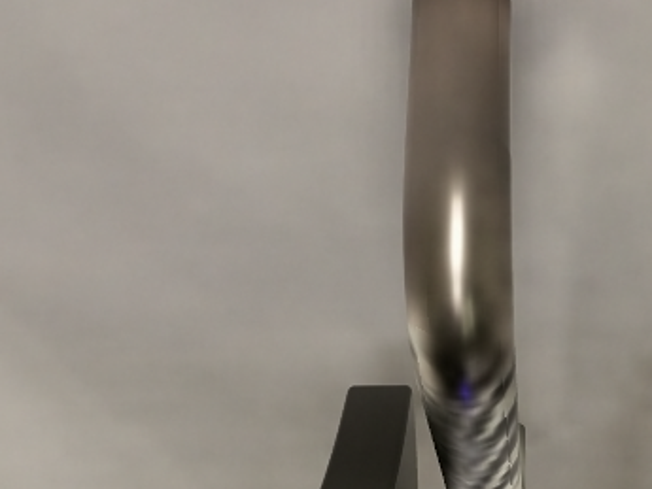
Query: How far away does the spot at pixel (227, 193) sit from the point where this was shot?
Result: 11.1 cm or so.
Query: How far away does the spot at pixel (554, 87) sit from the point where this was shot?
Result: 9.0 cm or so.
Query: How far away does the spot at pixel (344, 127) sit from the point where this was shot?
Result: 9.9 cm or so.
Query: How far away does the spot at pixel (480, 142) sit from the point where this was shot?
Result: 7.2 cm or so.
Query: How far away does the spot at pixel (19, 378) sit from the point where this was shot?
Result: 16.2 cm or so.
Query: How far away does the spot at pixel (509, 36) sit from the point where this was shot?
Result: 7.9 cm or so.
